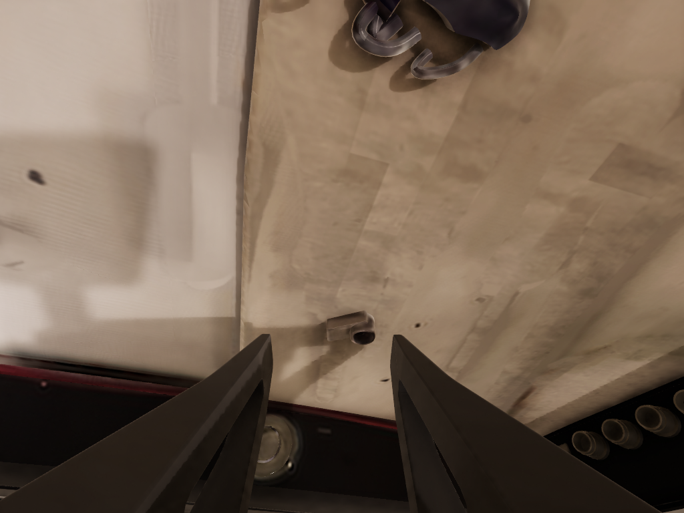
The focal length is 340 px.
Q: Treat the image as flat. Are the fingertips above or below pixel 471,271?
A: Below
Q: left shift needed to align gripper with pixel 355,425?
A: Nope
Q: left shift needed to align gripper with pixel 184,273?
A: Yep
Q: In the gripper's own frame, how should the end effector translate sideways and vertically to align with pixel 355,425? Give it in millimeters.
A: Right by 11 mm, then down by 72 mm
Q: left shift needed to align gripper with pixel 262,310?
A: Yep
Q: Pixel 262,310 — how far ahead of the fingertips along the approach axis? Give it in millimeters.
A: 10 mm
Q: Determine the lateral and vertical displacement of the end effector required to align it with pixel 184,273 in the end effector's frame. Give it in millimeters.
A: Left by 52 mm, then up by 22 mm
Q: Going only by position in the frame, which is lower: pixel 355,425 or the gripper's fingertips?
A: Pixel 355,425
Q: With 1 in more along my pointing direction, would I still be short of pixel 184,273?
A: Nope
